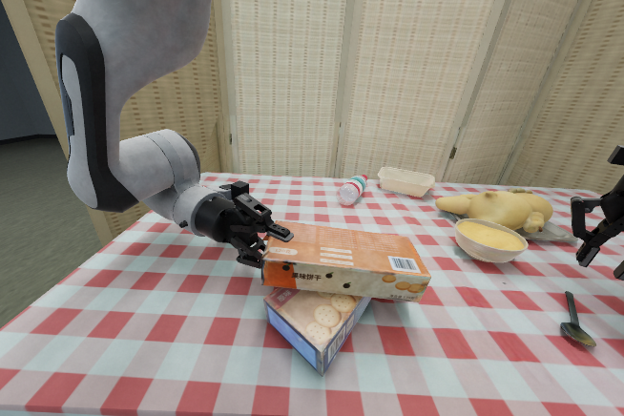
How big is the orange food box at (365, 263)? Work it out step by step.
Physical span ≈ 22.2 cm
Endpoints: (263, 252), (428, 270)
Span in the image = √((428 - 263)² + (270 - 252)²) = 166 px
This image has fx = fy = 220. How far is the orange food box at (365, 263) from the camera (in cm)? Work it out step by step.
Depth = focal length · physical span / span in the image = 220 · 22.2 / 166 = 29.4 cm
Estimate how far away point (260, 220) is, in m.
0.327
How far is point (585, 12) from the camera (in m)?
0.847
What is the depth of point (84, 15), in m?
0.201
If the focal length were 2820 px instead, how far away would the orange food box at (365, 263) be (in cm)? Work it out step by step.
Depth = focal length · physical span / span in the image = 2820 · 22.2 / 166 = 377.1 cm
